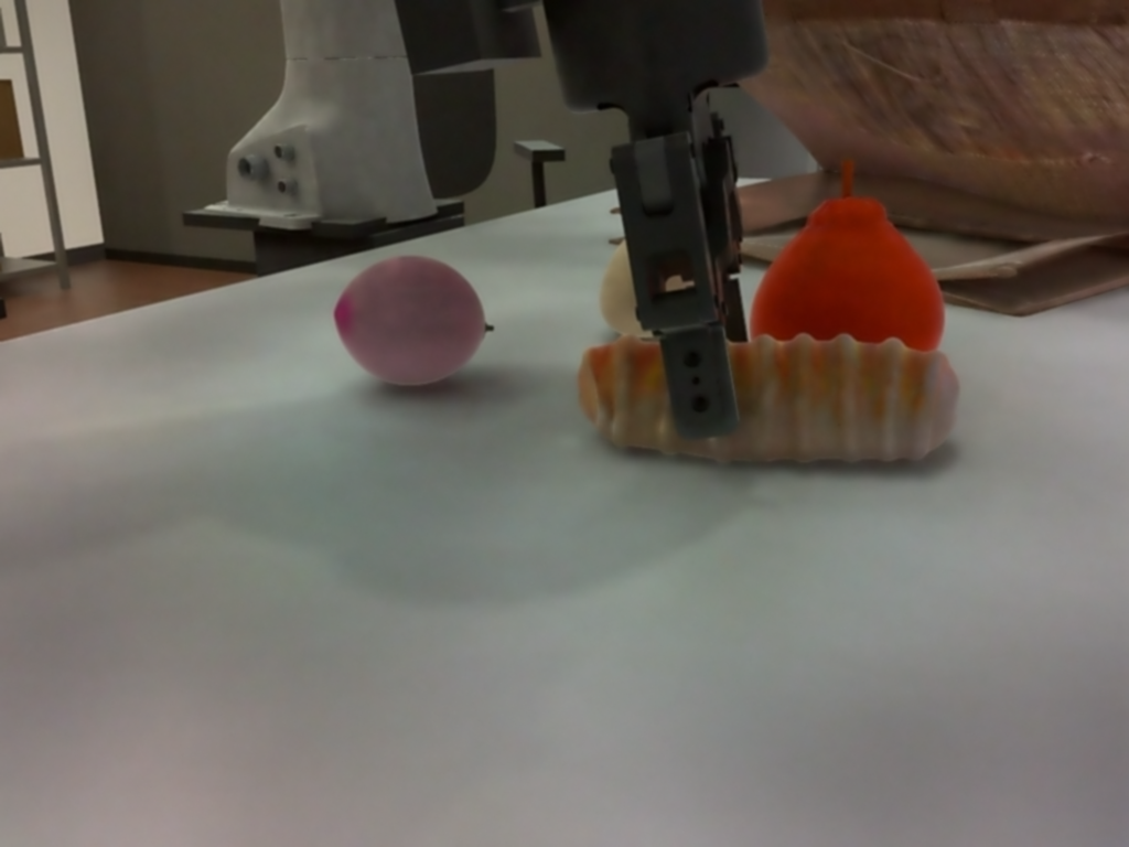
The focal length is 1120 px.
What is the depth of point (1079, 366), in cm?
52.8
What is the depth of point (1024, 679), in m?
0.268
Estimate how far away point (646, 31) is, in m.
0.361
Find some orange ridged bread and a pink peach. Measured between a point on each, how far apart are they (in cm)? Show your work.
Orange ridged bread: pixel (840, 392), depth ≈ 39.7 cm
Pink peach: pixel (380, 306), depth ≈ 47.9 cm
Gap across the image ≈ 18.1 cm
Depth gap = 47.9 − 39.7 = 8.2 cm
Straight-line distance = √(gap across the image² + depth gap²) = √(18.1² + 8.2²) = 19.9 cm
